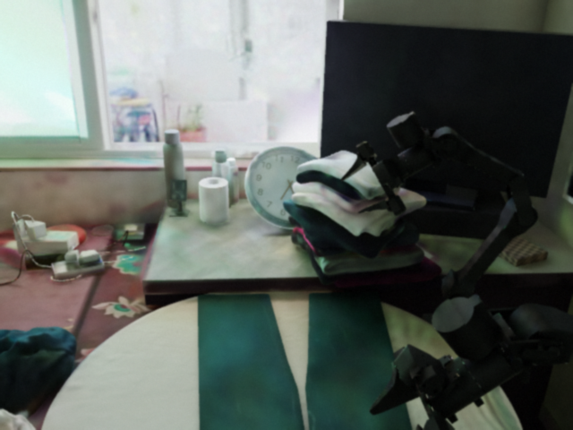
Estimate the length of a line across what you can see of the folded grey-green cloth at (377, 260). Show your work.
True span ≈ 30.5 cm
Edge pixels: (318, 263), (423, 258)
Span in the image = √((423 - 318)² + (263 - 258)²) = 105 px
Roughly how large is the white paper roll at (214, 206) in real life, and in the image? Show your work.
True span ≈ 15.9 cm
Edge pixels: (213, 177), (215, 223)
Span in the image = √((215 - 213)² + (223 - 177)²) = 46 px
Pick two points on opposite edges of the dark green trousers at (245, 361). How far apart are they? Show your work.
True span ≈ 20.9 cm
Edge pixels: (198, 361), (288, 361)
Span in the image = 288 - 198 = 90 px
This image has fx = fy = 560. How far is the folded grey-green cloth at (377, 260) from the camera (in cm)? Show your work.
Depth = focal length · true span / span in the image = 560 · 30.5 / 105 = 162.7 cm
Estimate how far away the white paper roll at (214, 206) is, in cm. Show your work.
Depth = focal length · true span / span in the image = 560 · 15.9 / 46 = 193.6 cm
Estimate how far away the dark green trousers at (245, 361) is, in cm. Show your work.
Depth = focal length · true span / span in the image = 560 · 20.9 / 90 = 130.0 cm
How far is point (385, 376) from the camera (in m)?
1.278
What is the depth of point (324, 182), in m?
1.509
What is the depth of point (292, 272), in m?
1.617
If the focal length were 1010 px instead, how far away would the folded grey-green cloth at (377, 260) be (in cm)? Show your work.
Depth = focal length · true span / span in the image = 1010 · 30.5 / 105 = 293.4 cm
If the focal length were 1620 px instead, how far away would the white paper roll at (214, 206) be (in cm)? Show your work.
Depth = focal length · true span / span in the image = 1620 · 15.9 / 46 = 560.0 cm
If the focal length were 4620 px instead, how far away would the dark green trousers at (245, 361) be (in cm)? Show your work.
Depth = focal length · true span / span in the image = 4620 · 20.9 / 90 = 1072.9 cm
